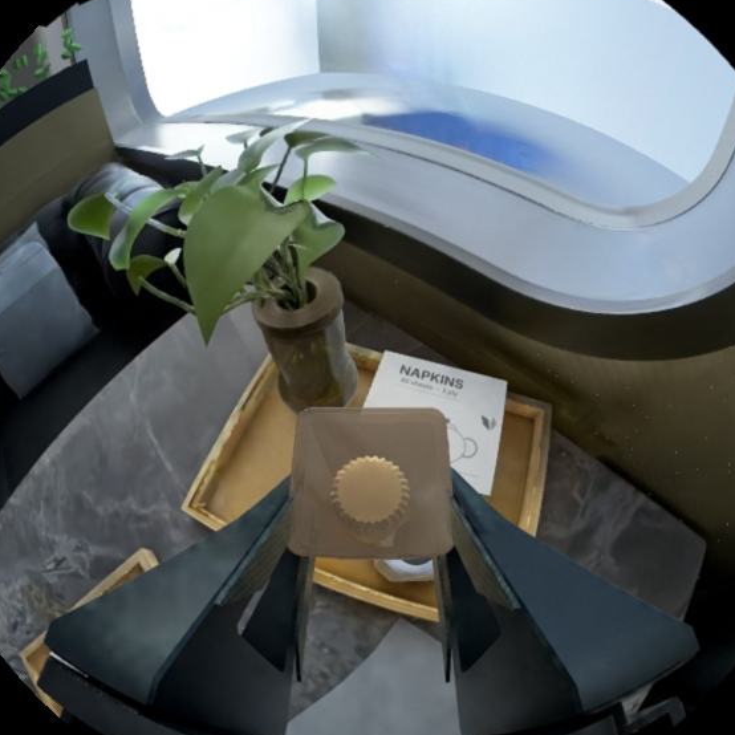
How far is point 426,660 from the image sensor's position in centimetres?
18.3

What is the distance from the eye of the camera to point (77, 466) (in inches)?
10.50

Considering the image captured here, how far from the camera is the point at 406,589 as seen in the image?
21.5 cm

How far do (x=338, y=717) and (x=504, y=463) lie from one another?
26.7 centimetres

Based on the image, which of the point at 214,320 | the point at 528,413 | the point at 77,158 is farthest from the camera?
the point at 77,158

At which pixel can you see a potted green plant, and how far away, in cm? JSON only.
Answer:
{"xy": [305, 352], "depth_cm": 22.1}

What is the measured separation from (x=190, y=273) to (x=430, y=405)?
0.194m

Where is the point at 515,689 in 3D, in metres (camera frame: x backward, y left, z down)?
(-0.029, -0.021, 0.048)

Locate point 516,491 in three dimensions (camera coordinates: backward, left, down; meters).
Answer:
(-0.255, -0.130, 0.110)

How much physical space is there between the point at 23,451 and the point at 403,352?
105.7cm

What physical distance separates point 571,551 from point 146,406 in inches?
17.93

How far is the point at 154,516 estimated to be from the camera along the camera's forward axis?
0.247m

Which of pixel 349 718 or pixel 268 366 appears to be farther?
pixel 268 366

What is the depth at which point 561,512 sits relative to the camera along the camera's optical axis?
0.803 feet

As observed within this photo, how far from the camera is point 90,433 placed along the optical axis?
0.291m

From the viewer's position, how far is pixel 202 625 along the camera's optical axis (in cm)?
3.1

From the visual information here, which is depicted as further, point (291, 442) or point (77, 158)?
point (77, 158)

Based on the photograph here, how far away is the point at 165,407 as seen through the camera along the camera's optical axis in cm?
31.2
